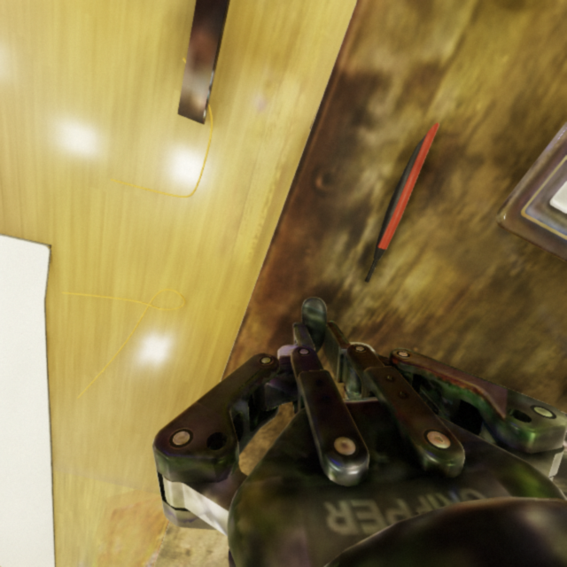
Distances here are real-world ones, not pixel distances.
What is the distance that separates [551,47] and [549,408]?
6.26 inches

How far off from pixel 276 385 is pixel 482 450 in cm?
7.2

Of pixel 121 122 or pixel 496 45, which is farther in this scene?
pixel 121 122

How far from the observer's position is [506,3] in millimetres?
114

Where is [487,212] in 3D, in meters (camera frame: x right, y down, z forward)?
(0.119, -0.042, 0.151)

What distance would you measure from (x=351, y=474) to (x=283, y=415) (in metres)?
0.181

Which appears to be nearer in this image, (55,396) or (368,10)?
(368,10)

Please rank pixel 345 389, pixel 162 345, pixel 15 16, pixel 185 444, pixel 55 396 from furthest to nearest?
pixel 55 396 > pixel 162 345 > pixel 15 16 > pixel 345 389 > pixel 185 444

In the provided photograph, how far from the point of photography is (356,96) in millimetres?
130

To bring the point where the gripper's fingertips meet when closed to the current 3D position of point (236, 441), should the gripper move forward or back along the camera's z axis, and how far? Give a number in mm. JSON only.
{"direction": "back", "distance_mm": 95}

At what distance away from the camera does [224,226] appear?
918 millimetres

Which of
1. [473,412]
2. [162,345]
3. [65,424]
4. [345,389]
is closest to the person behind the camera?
[473,412]

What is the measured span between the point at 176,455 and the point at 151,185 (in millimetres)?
975

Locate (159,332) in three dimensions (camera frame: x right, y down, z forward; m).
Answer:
(-0.536, 0.213, 1.119)

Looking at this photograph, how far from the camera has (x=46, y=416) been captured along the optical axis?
53.33 inches

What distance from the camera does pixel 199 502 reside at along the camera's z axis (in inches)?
2.69

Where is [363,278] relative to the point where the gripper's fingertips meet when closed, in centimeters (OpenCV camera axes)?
(3.4, -3.8, 0.1)

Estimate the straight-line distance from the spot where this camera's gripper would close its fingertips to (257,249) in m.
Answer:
0.805

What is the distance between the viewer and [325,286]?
174 mm

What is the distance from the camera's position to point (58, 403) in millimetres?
1323

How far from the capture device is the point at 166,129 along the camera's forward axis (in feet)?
2.622

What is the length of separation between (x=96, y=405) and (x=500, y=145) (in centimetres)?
174.3

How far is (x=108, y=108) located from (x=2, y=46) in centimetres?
30.2

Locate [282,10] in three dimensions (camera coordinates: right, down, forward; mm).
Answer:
(-3, -717, 677)

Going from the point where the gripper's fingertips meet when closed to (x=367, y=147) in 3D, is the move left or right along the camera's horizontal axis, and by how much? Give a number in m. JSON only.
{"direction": "right", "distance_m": 0.026}

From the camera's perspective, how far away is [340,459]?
63 mm

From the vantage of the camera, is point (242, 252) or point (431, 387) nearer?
point (431, 387)
